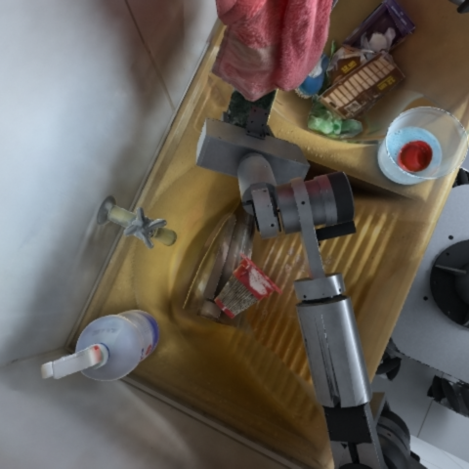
- Does the red bottle cap measure less than 90 mm from side to side? True or false?
- True.
- Which is more close to camera, the red bottle cap or the white bottle located at (126, 328)?
- The white bottle.
- How far from the camera would you say the green plastic bag is?
- About 835 mm.
